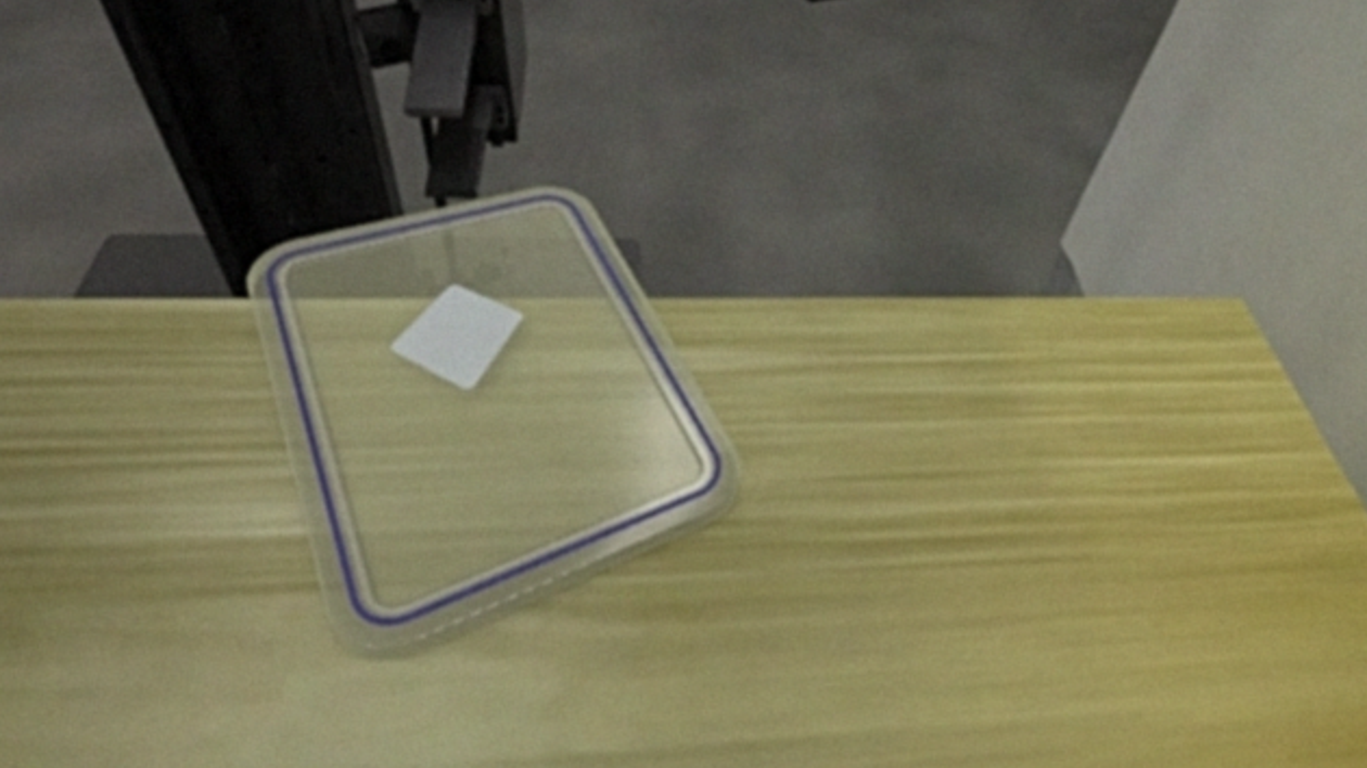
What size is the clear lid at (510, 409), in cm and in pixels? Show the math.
True span ≈ 14.9 cm
Endpoints: (291, 462), (687, 367)
Span in the image = √((687 − 291)² + (462 − 367)²) = 407 px
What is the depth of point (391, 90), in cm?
166.8
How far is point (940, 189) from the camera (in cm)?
165.6
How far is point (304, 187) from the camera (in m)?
0.73
